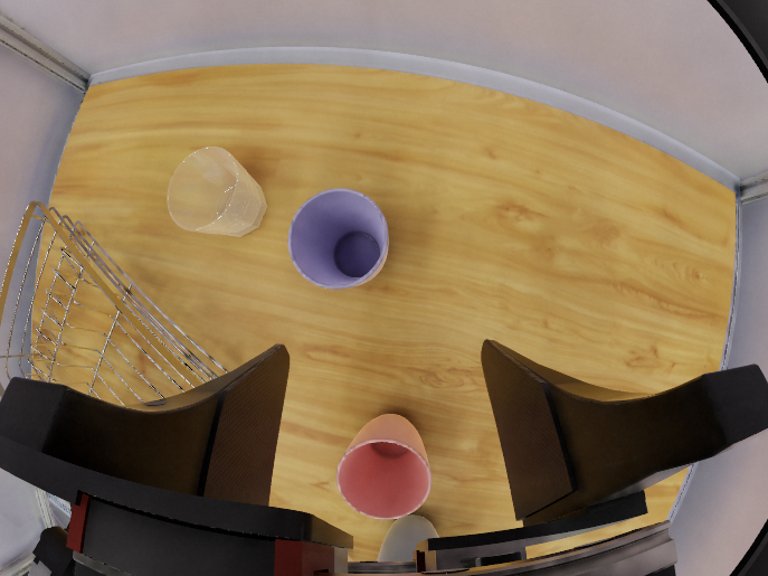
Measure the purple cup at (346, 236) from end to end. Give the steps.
Real size ~ 7.8 cm
Endpoints: (288, 244), (387, 232)
Size in pixels = sqrt((387 - 288)**2 + (244 - 232)**2) = 100 px
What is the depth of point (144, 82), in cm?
37.8
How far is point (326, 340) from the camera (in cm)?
37.2
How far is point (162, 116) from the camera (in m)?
0.377
